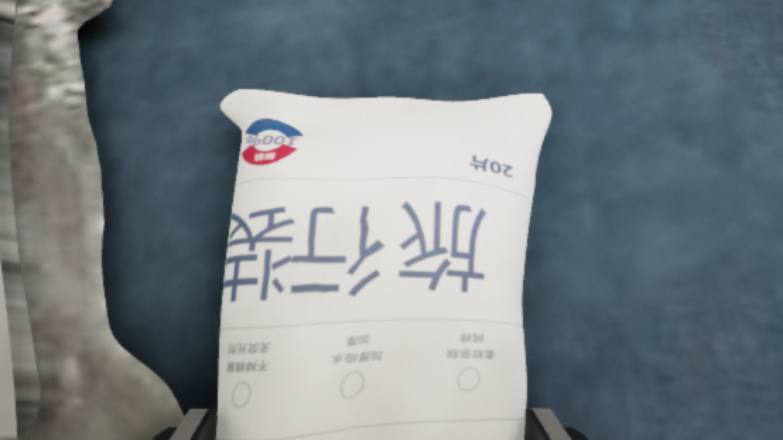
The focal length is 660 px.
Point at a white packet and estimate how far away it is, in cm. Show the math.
Pixel: (430, 313)
Opposite edges: (223, 291), (521, 300)
Apparent size = sqrt((521 - 223)^2 + (300 - 291)^2) = 298 px
Physical size ≈ 8.5 cm
Depth = focal length * physical size / apparent size = 660 * 8.5 / 298 = 18.8 cm
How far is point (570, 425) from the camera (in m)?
0.210
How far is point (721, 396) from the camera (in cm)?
21.3
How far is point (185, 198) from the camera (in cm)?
23.5
